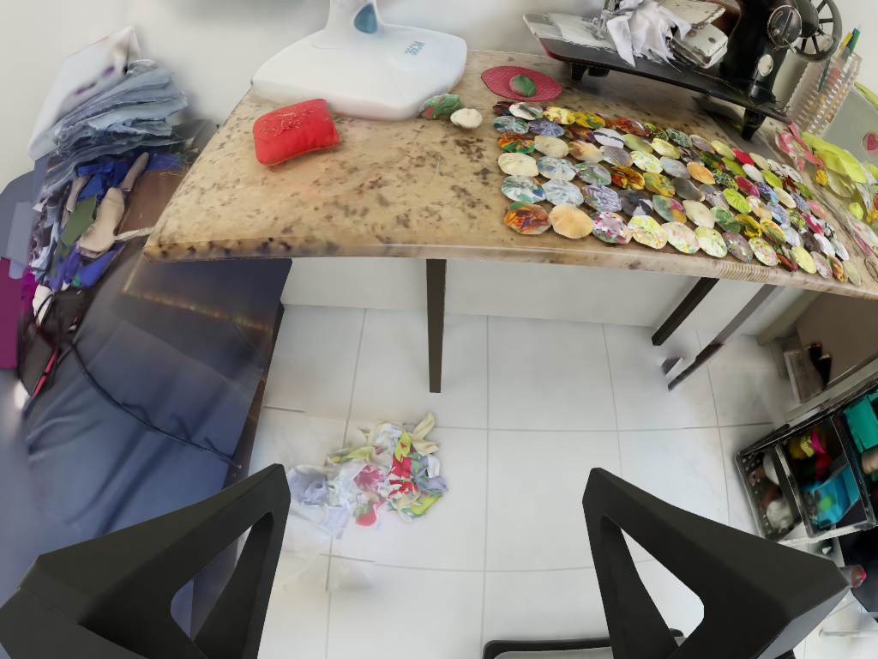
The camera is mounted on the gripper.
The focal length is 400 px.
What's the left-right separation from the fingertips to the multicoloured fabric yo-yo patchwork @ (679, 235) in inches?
right 8.1
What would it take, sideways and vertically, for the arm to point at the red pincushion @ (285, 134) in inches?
left 5.5, up 5.4
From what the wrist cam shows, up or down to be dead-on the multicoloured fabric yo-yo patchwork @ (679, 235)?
up
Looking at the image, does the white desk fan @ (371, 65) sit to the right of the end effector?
nope
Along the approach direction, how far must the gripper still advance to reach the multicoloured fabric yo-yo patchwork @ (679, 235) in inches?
8.5
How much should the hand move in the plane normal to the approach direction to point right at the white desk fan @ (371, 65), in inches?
left 2.8, up 8.7
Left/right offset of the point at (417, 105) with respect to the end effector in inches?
left 0.8
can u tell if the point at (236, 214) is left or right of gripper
left
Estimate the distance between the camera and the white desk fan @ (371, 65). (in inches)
14.5
